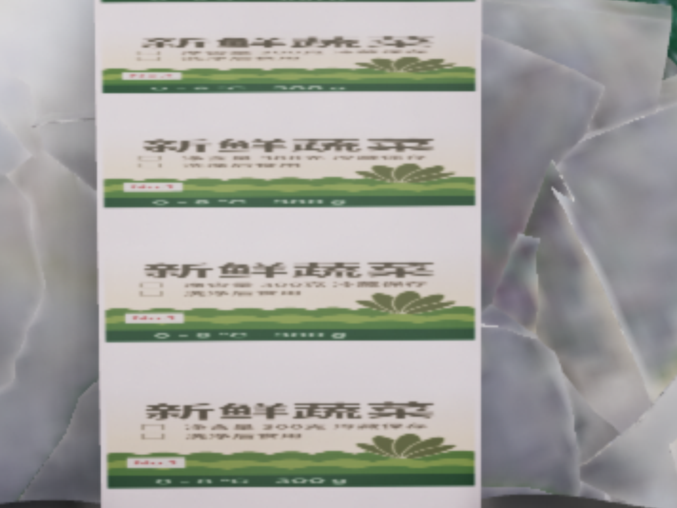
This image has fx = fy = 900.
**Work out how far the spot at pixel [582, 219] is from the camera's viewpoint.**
Approximately 15.6 centimetres.

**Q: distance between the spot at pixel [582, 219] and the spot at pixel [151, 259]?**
7.6 centimetres or so.

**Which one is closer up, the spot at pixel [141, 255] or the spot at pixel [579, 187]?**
The spot at pixel [141, 255], it seems.

